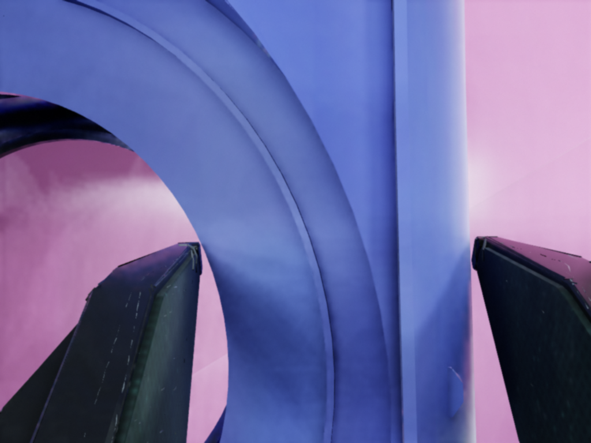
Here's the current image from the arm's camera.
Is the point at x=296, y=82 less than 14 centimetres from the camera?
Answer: yes
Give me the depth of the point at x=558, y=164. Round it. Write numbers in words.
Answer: eighteen centimetres
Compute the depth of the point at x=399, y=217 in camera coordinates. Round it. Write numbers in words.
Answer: seven centimetres
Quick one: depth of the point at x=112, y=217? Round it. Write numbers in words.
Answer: twenty centimetres
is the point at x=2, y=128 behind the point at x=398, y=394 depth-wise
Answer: yes
